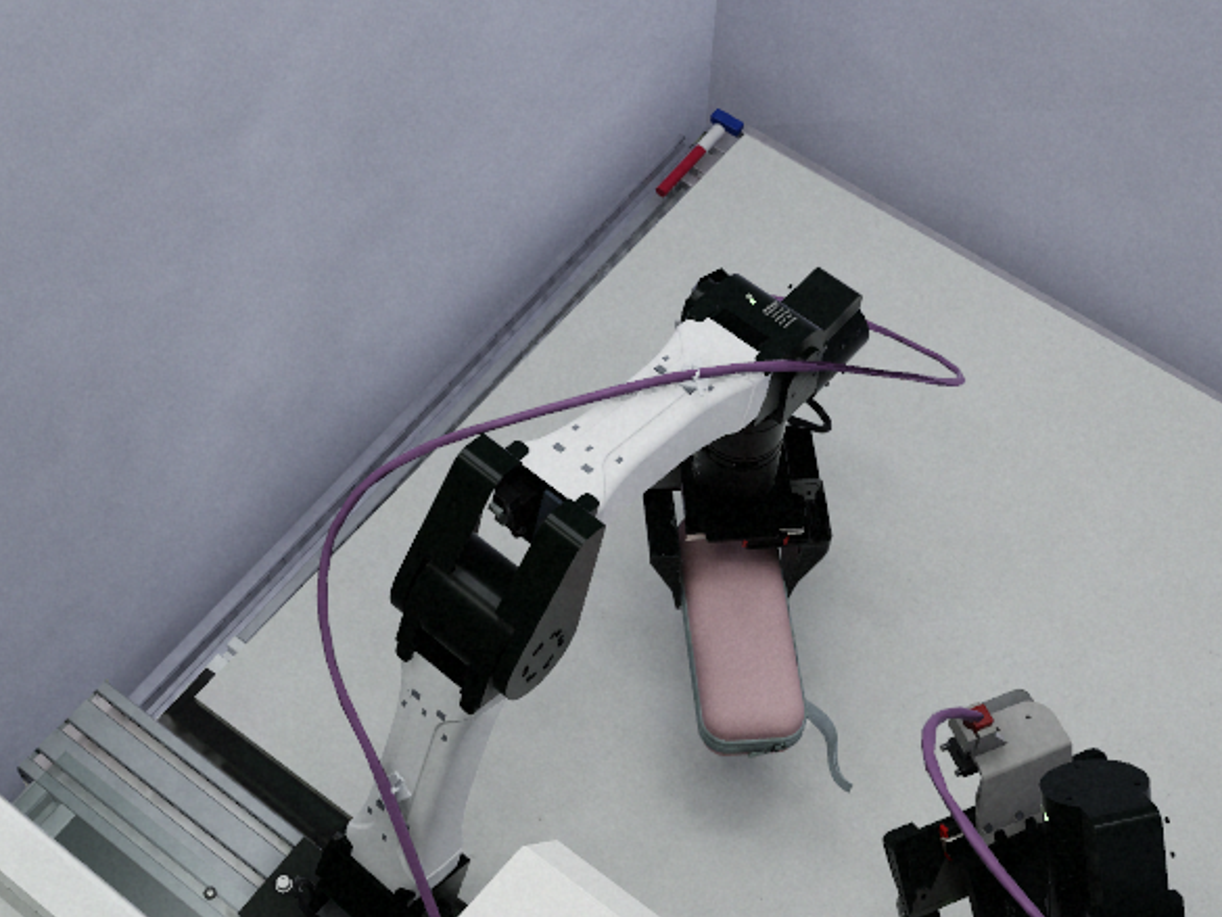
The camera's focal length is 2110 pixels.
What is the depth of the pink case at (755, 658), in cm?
143.2
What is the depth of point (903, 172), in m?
1.828
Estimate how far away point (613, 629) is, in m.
1.609
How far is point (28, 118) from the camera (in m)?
1.154
